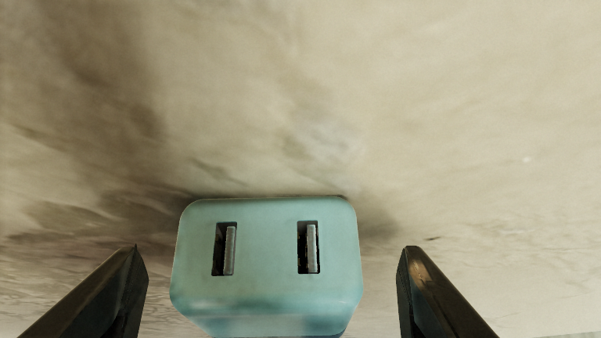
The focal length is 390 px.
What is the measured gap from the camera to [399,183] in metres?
0.089

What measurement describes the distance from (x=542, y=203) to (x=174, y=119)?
9.1 cm

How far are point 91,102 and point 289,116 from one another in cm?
3.2

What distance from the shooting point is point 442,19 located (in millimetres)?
52

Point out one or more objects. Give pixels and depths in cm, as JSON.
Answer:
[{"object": "blue plug", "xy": [301, 271], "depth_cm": 9.1}]

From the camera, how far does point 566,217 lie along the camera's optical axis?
4.26 inches

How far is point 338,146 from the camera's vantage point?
0.250 ft

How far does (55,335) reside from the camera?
70 mm

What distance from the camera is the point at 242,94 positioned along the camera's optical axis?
6.3 cm

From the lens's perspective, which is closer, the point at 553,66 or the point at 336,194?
the point at 553,66

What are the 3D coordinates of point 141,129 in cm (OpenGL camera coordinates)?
(-2.8, 0.7, -7.0)

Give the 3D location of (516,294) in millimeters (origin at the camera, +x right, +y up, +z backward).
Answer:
(101, -59, -183)

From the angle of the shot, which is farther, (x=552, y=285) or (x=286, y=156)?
(x=552, y=285)

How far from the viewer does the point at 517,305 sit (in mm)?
204

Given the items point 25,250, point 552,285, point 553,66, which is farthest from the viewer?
point 552,285

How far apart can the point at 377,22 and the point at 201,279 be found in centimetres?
6.0

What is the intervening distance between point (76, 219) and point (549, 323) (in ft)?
0.923

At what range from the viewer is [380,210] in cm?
10.1
